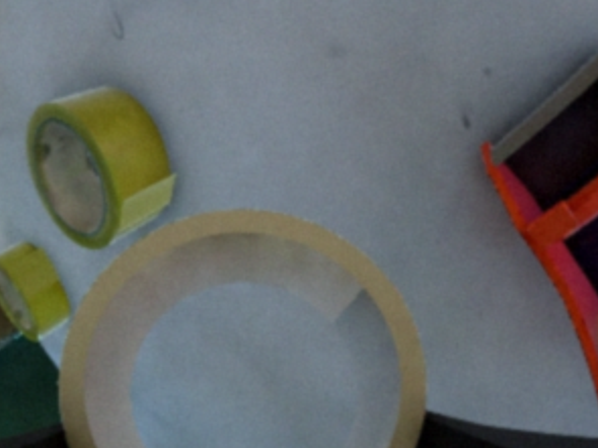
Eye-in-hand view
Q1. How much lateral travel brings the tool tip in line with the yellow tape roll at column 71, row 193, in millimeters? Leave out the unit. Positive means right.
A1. -131

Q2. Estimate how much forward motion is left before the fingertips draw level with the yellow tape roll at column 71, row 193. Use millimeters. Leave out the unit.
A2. 209

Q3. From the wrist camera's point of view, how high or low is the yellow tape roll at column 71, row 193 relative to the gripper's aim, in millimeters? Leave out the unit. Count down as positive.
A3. -51

